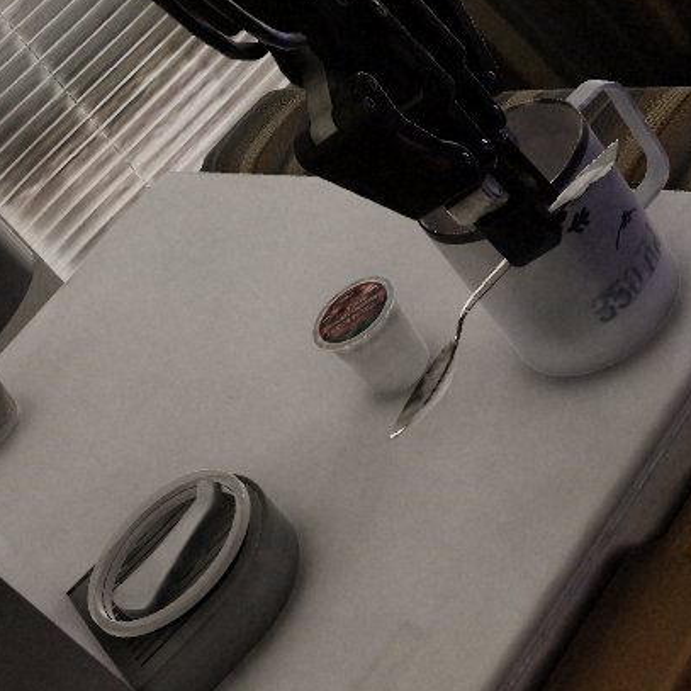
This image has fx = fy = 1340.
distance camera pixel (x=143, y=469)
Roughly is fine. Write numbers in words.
Seventy-nine centimetres.
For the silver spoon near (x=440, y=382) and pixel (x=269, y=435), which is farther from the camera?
Pixel (x=269, y=435).
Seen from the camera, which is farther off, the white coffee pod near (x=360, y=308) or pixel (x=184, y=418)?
Pixel (x=184, y=418).
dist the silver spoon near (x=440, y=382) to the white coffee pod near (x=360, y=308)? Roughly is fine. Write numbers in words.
Nineteen centimetres.
